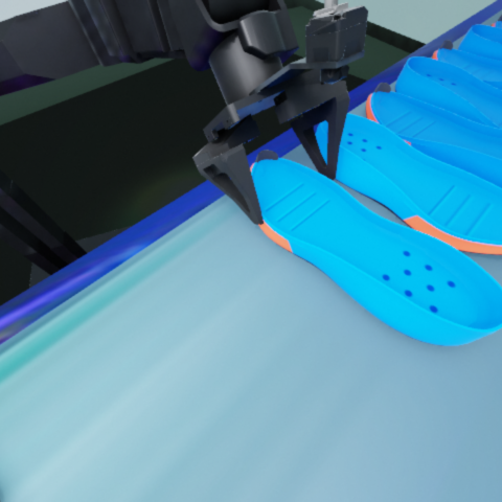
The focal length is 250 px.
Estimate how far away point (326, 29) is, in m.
0.138
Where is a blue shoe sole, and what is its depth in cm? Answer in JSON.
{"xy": [412, 290], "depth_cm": 19.1}
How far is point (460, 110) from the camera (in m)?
0.326
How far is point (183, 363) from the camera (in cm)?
19.1
